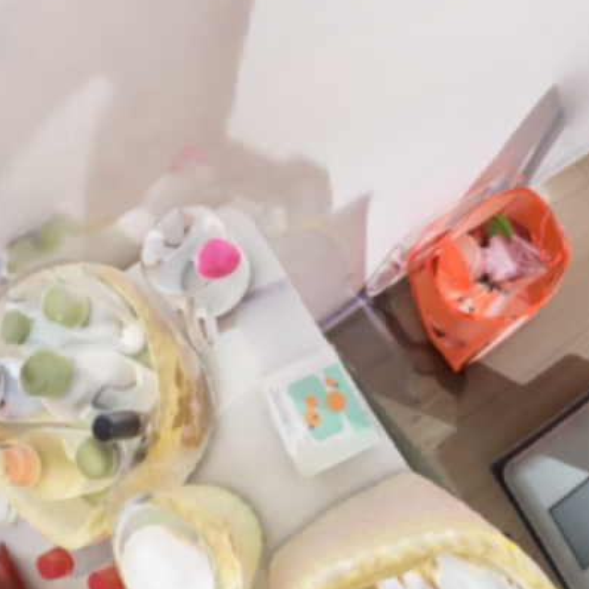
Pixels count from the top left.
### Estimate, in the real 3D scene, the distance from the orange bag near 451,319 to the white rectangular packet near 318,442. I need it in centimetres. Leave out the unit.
74.2

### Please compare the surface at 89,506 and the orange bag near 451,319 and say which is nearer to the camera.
surface at 89,506

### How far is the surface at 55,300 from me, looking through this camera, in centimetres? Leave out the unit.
24.8

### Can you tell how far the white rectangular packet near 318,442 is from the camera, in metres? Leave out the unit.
0.263

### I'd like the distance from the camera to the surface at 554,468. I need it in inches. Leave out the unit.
31.3

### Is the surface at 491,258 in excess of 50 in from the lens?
no

